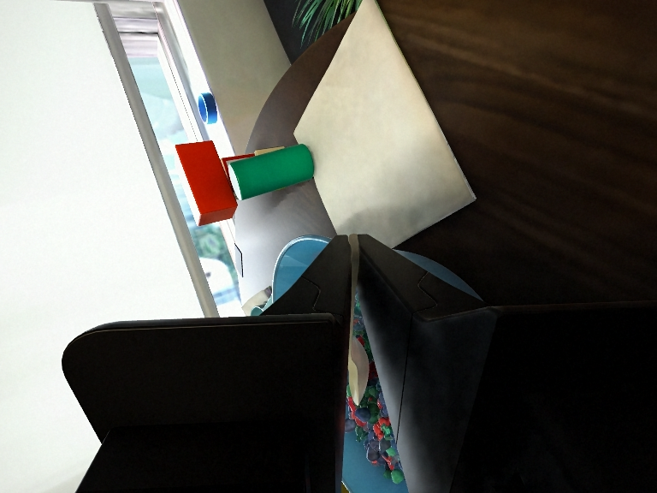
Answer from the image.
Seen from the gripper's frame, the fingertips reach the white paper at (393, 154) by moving 1 in right, 0 in up and 4 in forward.
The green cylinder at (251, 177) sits 6 in from the gripper's fingertips.
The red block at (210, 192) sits 7 in from the gripper's fingertips.
